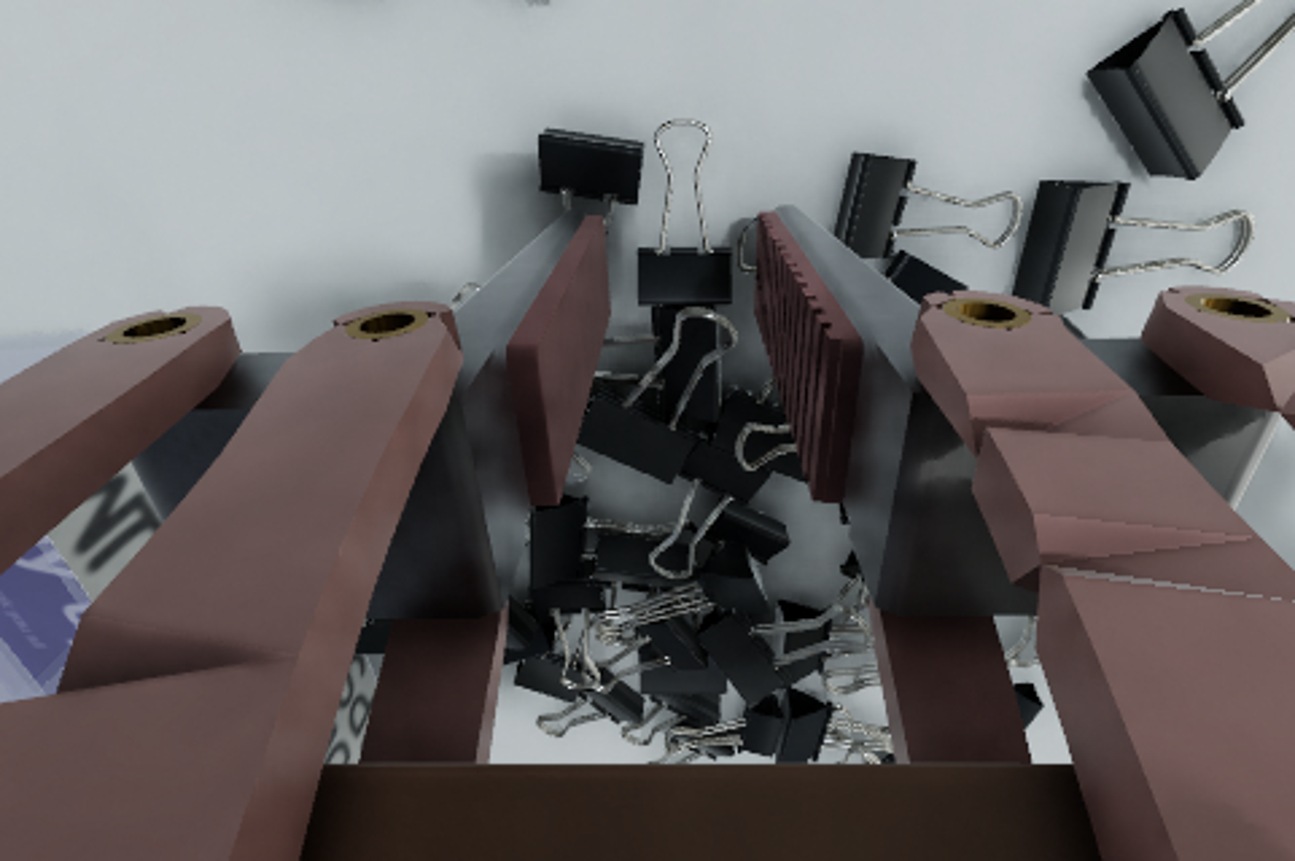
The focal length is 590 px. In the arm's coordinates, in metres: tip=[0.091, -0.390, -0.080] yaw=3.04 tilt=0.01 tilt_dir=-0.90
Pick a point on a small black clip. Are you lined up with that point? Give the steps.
Small black clip: at (706, 278)
Spot straight below the gripper: (681, 251)
Offset right in the picture ≈ 0.006 m
Offset up in the picture ≈ -0.005 m
Picture right, in the arm's axes = (cos(yaw), sin(yaw)) = (cos(3.04), sin(3.04)) = (-0.995, 0.101)
Picture up, in the arm's axes = (-sin(yaw), cos(yaw)) = (-0.101, -0.995)
Move = offset right · picture right + offset up · picture up = 0.006 · (-0.995, 0.101) + (-0.005) · (-0.101, -0.995) = (-0.005, 0.006) m
Goal = tip + move = (0.091, -0.390) + (-0.005, 0.006) = (0.086, -0.384) m
Distance to move = √((-0.005)² + 0.006²) = 0.008 m
Lined up (within 0.02 m)? 0.008 < 0.02, so yes
